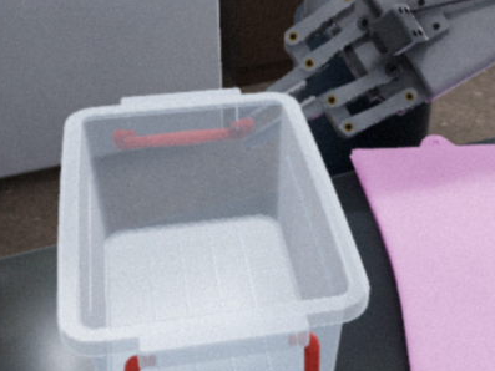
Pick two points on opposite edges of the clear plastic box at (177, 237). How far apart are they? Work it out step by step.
Actual size ≈ 14.2 cm
Opposite edges: (58, 237), (352, 237)
Size in the image = 352 - 58 = 294 px
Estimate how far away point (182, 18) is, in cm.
189.2
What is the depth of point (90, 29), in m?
1.815
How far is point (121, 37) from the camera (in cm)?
185.7
